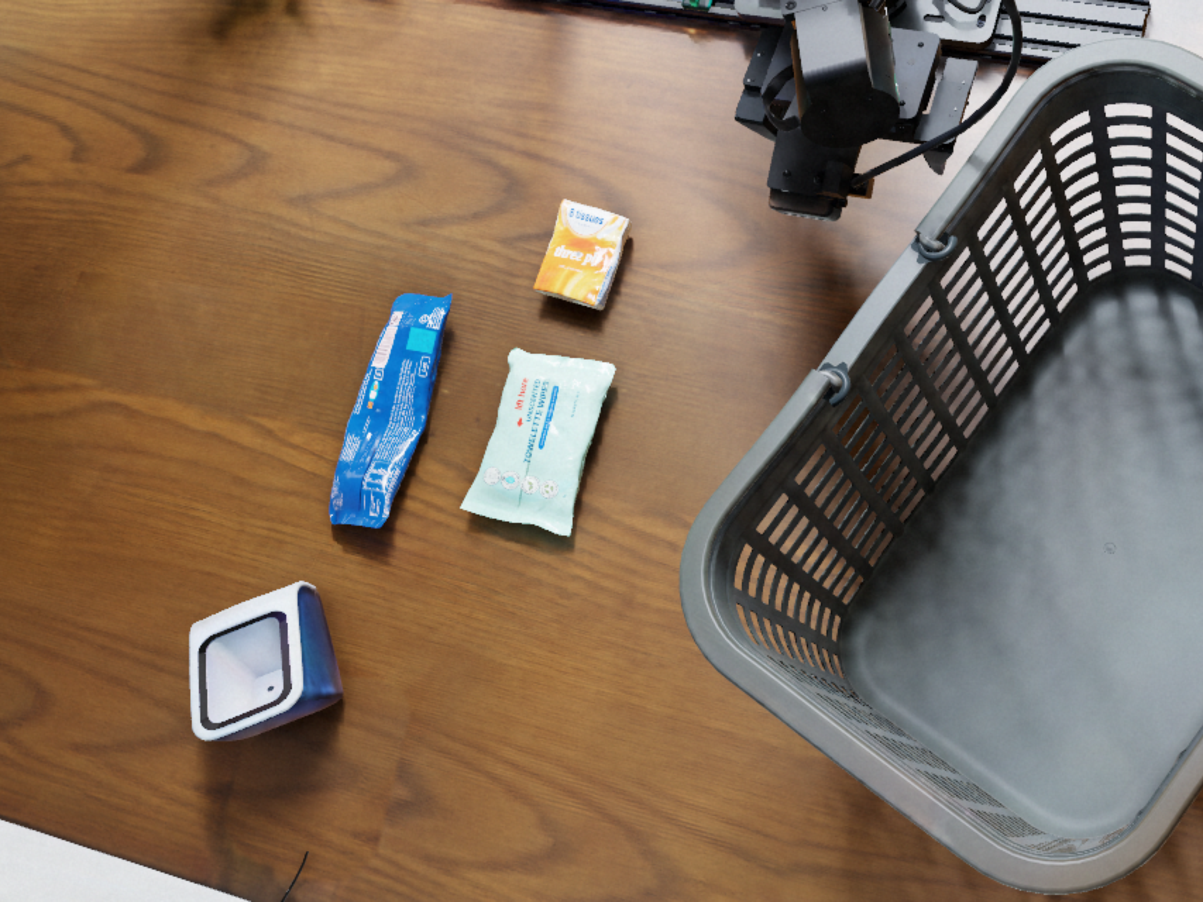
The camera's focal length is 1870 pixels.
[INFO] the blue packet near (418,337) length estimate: 0.19 m
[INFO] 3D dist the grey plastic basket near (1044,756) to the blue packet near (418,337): 0.56 m
